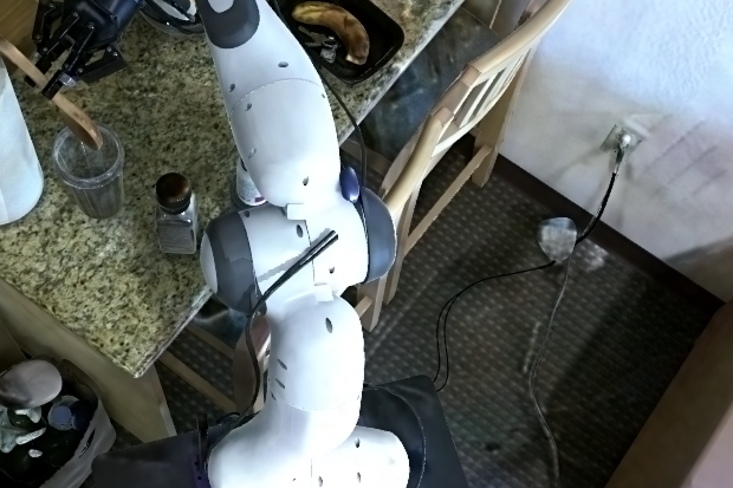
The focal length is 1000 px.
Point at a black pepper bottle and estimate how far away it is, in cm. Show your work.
Position in the image: (185, 234)
Endpoints: (156, 225), (197, 222)
Size in pixels = √((197 - 156)² + (225 - 222)²) = 41 px
Physical size ≈ 6.2 cm
Depth = focal length · physical size / size in pixels = 1000 · 6.2 / 41 = 151.2 cm
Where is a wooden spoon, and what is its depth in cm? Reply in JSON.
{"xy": [91, 137], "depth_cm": 139.5}
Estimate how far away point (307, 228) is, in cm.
106.3
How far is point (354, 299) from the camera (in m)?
2.596
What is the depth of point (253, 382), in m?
1.840
